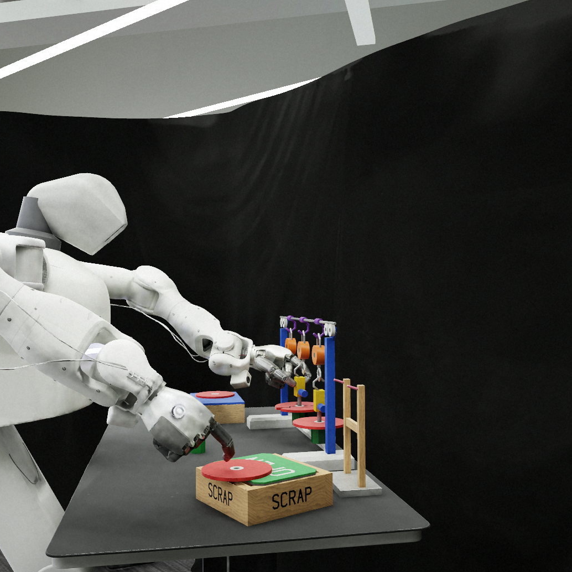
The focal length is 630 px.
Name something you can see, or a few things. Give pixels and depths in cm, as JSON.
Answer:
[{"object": "sign", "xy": [287, 473], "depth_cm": 109.2}, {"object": "red disc", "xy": [234, 469], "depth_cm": 109.7}, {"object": "signpost", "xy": [359, 481], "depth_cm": 117.7}]

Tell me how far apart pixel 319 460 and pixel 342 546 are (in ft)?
1.14

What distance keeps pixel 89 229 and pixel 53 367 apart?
1.778ft

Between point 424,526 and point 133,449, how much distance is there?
80.6 cm

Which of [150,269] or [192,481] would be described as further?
[150,269]

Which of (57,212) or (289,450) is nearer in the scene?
(57,212)

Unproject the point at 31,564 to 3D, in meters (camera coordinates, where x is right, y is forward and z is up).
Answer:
(-0.560, 1.382, -0.613)

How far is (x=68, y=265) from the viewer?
1.38 metres

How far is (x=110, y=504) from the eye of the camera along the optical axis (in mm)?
1130

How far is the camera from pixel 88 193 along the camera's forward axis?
4.649 feet

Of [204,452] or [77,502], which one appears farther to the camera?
[204,452]

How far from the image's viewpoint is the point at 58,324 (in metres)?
0.95

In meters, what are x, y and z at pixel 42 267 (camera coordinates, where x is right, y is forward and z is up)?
(-0.493, 1.283, 0.037)

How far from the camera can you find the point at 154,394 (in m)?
0.99

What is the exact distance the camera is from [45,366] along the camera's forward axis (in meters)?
0.95

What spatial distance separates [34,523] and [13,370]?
1.182 feet

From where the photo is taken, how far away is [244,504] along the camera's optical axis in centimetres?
102.1

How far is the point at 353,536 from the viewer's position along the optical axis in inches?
39.03
